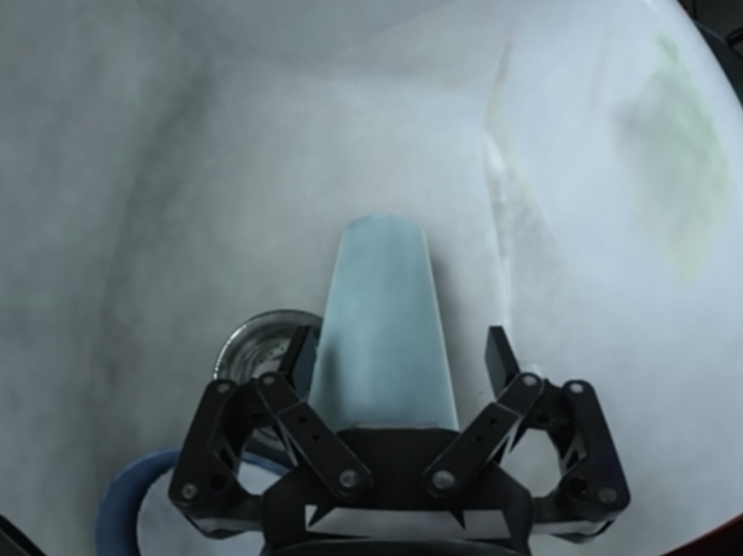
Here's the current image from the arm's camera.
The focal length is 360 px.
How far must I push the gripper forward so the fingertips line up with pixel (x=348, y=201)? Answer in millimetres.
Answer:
108
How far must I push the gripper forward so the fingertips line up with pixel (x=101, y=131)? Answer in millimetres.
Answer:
45
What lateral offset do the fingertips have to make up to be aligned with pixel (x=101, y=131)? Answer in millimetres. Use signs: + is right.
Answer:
-212
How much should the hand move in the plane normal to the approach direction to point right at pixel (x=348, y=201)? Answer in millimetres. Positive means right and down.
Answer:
(-40, -40)
